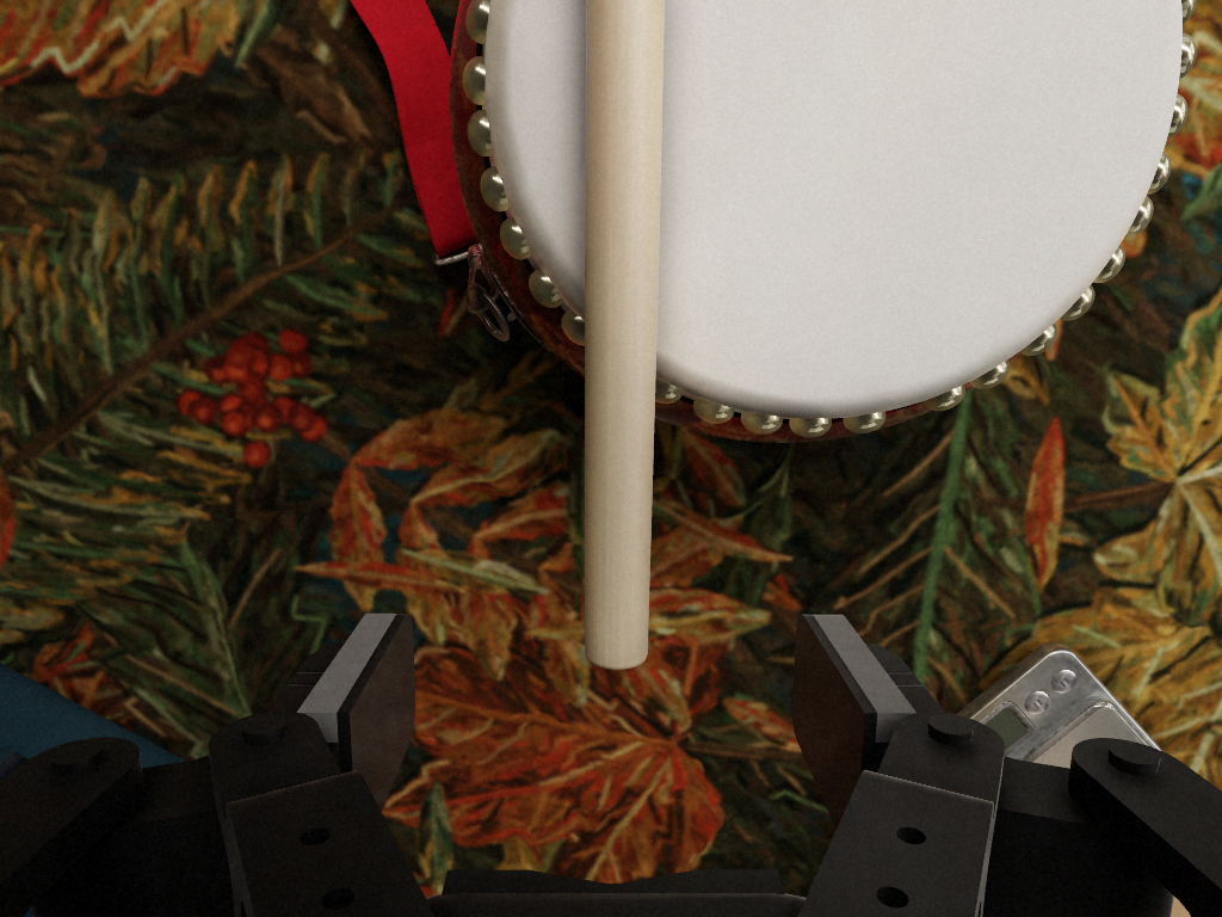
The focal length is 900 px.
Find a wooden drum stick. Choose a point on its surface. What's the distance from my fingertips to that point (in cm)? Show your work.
Where the fingertips would meet: pixel (605, 670), depth: about 15.1 cm
Wooden drum stick: pixel (621, 166), depth: about 18.7 cm
Ahead = object depth - fingertip depth = 18.7 - 15.1 = 3.6 cm
Right of the fingertips: about 0.3 cm
Down from the fingertips: about -9.6 cm
Straight-line distance = sqrt(ahead^2 + right^2 + down^2) = sqrt(3.6^2 + 0.3^2 + (-9.6)^2) = 10.3 cm
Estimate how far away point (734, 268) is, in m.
0.207
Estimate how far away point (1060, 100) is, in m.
0.202
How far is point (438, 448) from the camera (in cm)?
33.1
